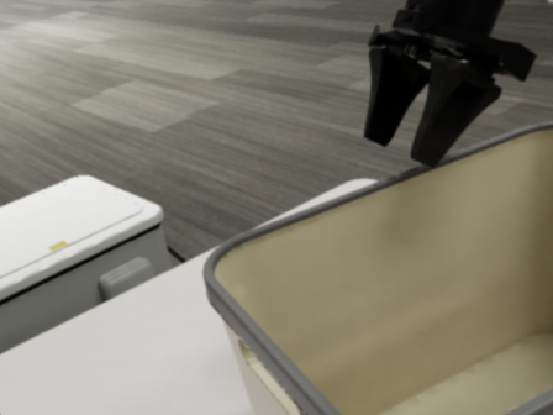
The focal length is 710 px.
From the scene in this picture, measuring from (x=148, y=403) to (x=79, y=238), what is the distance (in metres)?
1.277

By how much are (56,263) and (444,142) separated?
146.1 cm

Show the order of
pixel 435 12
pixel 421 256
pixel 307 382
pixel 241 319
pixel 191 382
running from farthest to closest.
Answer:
pixel 191 382
pixel 421 256
pixel 435 12
pixel 241 319
pixel 307 382

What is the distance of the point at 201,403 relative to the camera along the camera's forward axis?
2.169 ft

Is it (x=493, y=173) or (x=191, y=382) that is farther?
(x=191, y=382)

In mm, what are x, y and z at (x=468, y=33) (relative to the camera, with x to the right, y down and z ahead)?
(131, -118, 485)

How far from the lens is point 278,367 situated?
36.1cm

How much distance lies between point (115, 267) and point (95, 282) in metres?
0.066

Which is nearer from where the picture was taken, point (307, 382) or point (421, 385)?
point (307, 382)

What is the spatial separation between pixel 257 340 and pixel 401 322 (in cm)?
23.6

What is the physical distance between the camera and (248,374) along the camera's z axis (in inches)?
18.03

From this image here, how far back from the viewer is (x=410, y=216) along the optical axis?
1.831 feet

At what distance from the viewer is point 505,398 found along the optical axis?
0.598 metres

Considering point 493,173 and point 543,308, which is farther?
point 543,308

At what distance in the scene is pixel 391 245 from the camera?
55.8cm

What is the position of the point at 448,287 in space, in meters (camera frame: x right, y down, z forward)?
(0.147, 0.068, 0.599)

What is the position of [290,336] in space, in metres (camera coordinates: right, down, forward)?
(0.011, 0.099, 0.538)

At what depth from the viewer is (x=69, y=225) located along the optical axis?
6.464 feet

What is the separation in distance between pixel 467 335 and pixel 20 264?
1.429 metres

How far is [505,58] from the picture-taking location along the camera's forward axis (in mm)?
463

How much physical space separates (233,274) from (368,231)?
0.115 m

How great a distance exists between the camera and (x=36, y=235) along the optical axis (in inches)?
76.59

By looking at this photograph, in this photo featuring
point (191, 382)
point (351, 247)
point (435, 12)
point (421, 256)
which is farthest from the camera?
point (191, 382)
